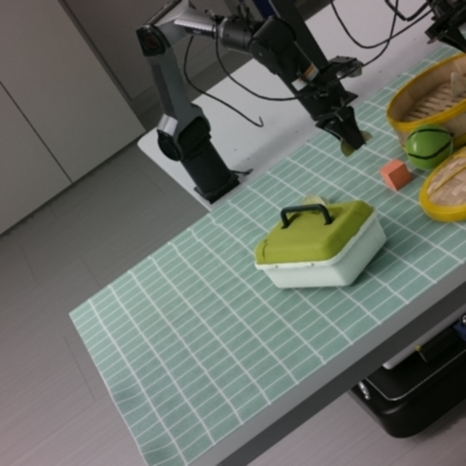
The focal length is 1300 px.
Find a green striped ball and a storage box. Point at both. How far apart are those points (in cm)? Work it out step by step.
Green striped ball: pixel (437, 142), depth ≈ 206.2 cm
Storage box: pixel (346, 242), depth ≈ 192.1 cm
Difference across the image ≈ 22.0 cm
Depth difference = 206.2 - 192.1 = 14.1 cm
Total distance = √(difference across the image² + depth difference²) = √(22.0² + 14.1²) = 26.1 cm
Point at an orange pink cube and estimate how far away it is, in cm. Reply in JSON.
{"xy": [398, 169], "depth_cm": 210.9}
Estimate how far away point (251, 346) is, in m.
1.96
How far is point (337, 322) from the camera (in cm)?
187.0
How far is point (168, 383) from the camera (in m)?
2.01
